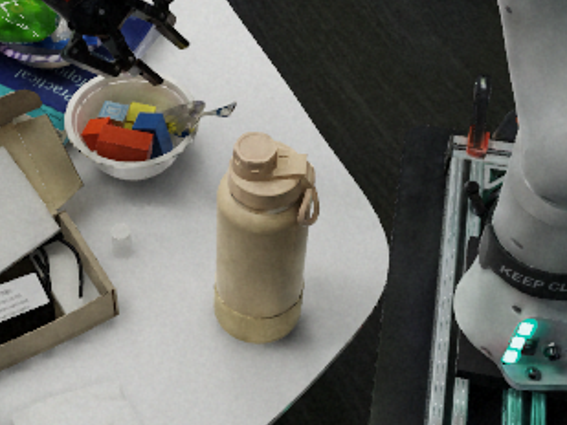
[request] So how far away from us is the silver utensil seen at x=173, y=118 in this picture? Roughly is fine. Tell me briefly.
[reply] 1.4m or so.
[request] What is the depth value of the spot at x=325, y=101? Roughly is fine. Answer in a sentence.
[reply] It's roughly 2.5m from the lens.
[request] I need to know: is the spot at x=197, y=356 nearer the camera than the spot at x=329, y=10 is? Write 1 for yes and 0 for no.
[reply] 1
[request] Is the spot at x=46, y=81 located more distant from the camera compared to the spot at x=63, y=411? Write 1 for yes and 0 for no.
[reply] 1
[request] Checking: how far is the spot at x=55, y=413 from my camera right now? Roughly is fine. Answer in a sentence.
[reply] It's about 1.2m away.
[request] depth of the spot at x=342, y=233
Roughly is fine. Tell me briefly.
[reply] Looks like 1.3m.
